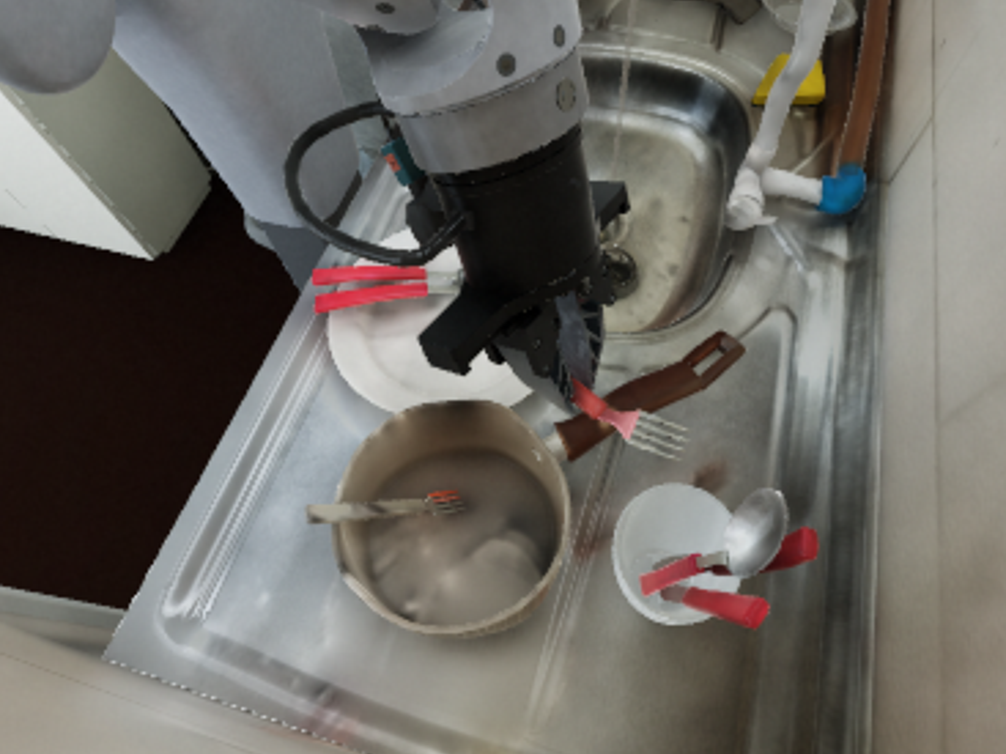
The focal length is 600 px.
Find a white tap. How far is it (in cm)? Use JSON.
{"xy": [766, 179], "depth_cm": 62.9}
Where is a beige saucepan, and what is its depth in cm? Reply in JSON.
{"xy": [489, 582], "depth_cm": 48.8}
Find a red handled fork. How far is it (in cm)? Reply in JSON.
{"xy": [596, 409], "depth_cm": 34.4}
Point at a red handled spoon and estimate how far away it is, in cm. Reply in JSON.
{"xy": [744, 557], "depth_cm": 35.0}
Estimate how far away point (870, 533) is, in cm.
46.3
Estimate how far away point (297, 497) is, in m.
0.532
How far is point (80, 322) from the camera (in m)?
1.783
